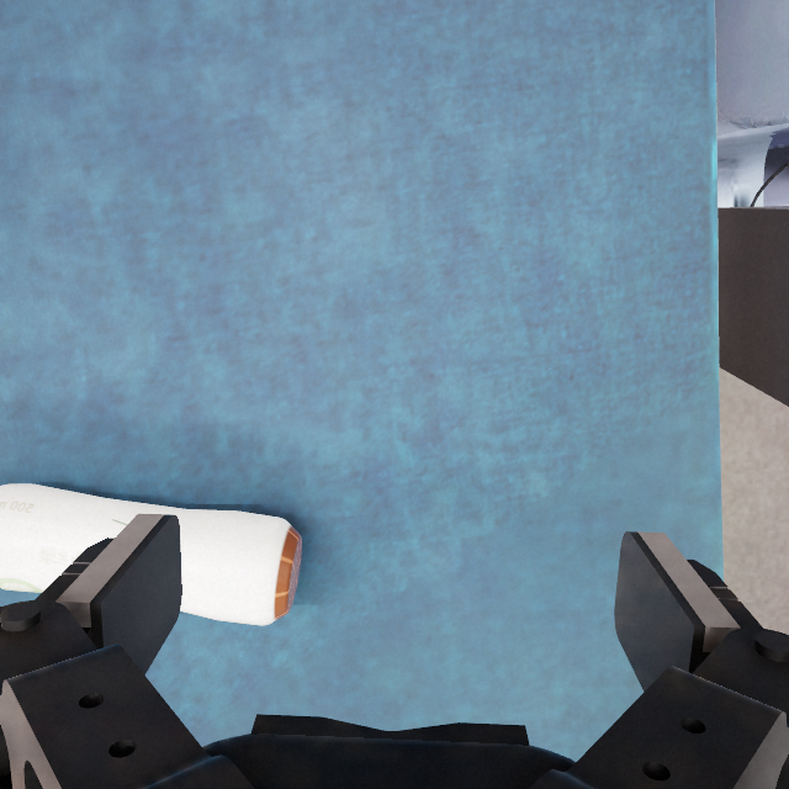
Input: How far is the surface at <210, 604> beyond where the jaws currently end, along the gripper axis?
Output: 24.0 cm forward.
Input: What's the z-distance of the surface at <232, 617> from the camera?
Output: Roughly 42.6 cm.
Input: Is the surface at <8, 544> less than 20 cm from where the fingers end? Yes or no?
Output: no
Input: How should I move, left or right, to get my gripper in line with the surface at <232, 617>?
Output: Looks like left.
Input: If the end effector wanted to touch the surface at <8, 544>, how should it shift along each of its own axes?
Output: The hand-frame displacement from the fingertips to the surface at <8, 544> is 22.2 cm to the left, 11.0 cm down and 24.3 cm forward.
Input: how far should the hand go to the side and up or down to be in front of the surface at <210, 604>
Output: About 11.0 cm to the left and 14.4 cm down.
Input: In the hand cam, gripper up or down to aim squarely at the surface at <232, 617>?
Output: Go down to aim at the surface at <232, 617>.
